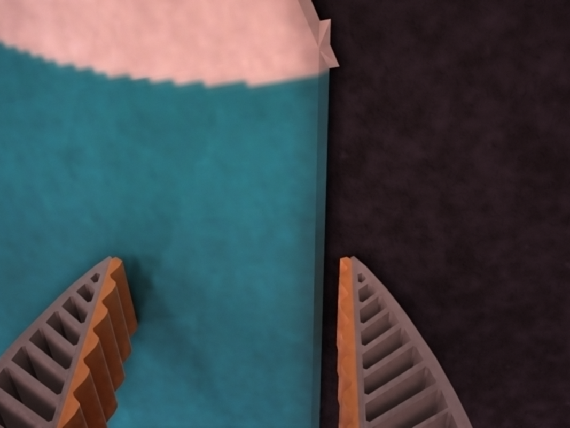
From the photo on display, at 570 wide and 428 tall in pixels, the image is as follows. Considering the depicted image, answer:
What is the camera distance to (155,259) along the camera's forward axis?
114 mm

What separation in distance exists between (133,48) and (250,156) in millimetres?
22

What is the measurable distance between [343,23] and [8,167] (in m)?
0.056

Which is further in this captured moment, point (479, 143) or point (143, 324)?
point (143, 324)

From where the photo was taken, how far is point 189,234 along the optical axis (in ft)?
0.362

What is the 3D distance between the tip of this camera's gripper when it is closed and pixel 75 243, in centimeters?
2.8

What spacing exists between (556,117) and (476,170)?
0.51 inches

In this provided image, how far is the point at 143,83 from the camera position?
10.1 centimetres

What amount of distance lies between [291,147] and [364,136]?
0.035 feet

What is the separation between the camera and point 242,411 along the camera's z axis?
0.410 ft

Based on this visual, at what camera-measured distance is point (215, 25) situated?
0.312 ft

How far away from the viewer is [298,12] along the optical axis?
9.2 centimetres

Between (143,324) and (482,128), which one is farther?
(143,324)

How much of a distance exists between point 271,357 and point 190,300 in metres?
0.016

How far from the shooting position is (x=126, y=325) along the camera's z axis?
116mm

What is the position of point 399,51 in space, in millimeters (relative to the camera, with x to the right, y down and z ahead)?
(16, -22, 96)

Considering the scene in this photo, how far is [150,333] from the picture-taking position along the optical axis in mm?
121

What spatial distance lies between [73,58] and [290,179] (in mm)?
35

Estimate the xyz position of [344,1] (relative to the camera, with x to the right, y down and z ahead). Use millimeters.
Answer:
(8, -28, 95)

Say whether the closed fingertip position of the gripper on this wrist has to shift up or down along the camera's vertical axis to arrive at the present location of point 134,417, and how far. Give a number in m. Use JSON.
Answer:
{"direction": "down", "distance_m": 0.021}

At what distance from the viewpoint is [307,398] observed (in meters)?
0.121

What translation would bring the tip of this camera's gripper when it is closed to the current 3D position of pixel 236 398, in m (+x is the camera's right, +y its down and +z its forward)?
(0.000, 0.016, 0.010)

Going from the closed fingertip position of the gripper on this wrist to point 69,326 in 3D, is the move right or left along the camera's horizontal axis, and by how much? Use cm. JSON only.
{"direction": "left", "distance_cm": 2.2}

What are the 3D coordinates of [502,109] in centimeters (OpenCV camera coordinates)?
(3.0, -1.4, 9.7)
